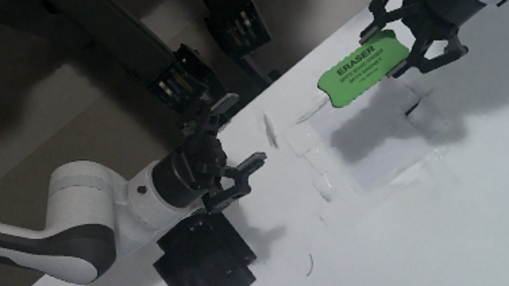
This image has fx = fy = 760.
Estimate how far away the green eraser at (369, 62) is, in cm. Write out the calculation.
True span ≈ 11.8 cm
Edges: (328, 95), (398, 40)
Apparent span = √((398 − 328)² + (95 − 40)²) = 89 px
Distance = focal length × true span / apparent span = 760 × 11.8 / 89 = 100.8 cm
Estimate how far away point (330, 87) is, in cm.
102.1
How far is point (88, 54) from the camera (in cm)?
214.1
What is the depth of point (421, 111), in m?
1.204
